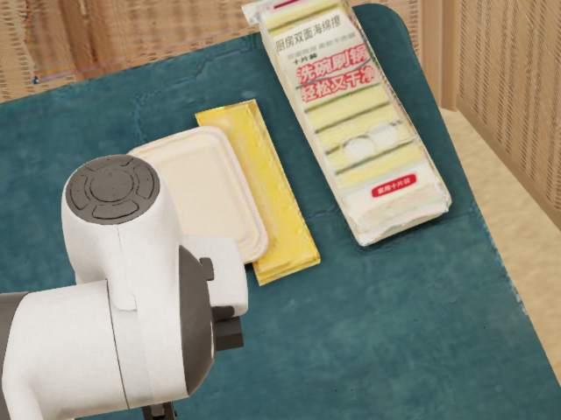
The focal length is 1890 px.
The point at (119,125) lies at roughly 7 feet from the camera.
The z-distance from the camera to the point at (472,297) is 7 feet.
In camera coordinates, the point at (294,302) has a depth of 7 feet.
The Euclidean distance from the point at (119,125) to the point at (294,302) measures 1 foot.
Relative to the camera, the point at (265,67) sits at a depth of 7 feet.
